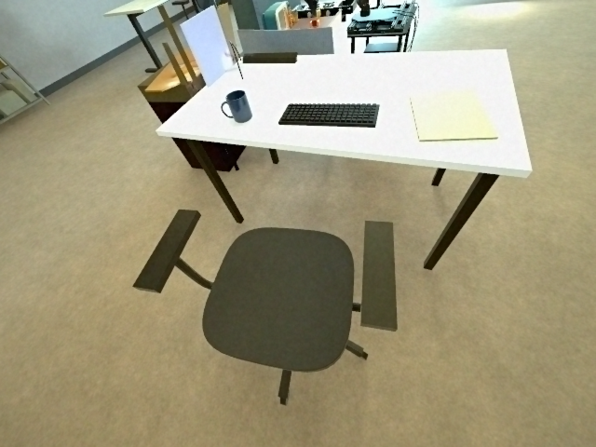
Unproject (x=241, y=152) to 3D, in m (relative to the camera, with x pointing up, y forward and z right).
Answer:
(0.622, 2.052, -0.492)

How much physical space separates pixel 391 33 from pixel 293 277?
5.171 feet

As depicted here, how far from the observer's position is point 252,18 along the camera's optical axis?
151.8cm

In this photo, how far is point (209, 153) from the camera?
1819mm

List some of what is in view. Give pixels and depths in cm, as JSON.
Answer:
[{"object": "computer keyboard", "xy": [298, 116], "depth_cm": 89.1}, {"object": "mug", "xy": [243, 112], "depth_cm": 92.5}]

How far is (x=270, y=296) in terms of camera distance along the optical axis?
0.766 meters

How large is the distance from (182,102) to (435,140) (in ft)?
4.871

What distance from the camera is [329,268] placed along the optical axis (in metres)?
0.790

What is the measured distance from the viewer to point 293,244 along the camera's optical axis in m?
0.867

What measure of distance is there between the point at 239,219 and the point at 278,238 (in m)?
0.743

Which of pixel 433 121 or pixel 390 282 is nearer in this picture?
pixel 390 282

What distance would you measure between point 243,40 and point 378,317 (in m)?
1.781

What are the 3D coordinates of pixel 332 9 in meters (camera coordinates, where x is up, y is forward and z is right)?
(1.510, 1.662, 0.247)

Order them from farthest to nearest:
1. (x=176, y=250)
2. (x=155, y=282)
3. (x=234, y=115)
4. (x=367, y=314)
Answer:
(x=234, y=115) > (x=176, y=250) > (x=155, y=282) > (x=367, y=314)

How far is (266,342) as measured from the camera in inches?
27.05

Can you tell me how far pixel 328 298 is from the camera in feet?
2.405

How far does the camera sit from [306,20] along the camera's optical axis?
1.713m
